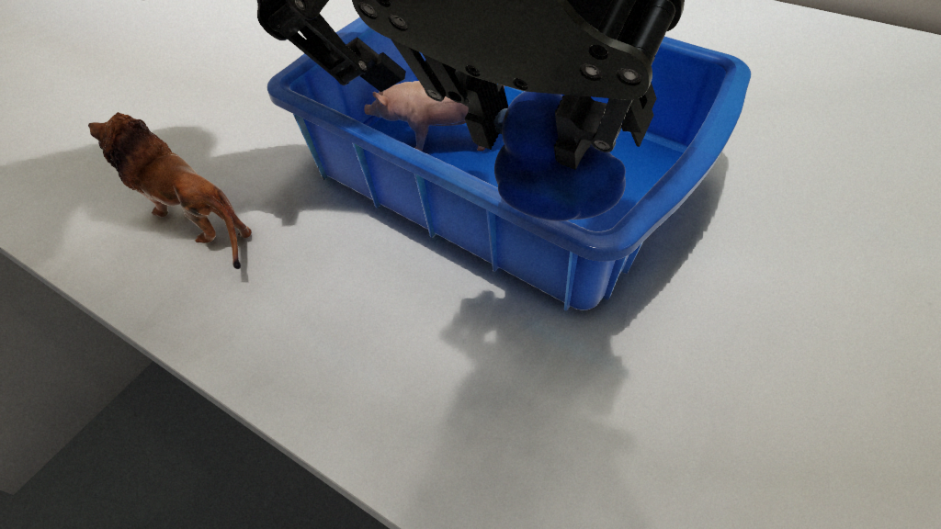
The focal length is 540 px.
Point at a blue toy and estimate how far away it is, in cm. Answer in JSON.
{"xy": [530, 123], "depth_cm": 19.2}
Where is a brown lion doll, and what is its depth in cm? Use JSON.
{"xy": [160, 178], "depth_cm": 32.1}
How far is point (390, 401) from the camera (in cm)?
27.9
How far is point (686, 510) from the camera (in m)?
0.24
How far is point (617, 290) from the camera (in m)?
0.31
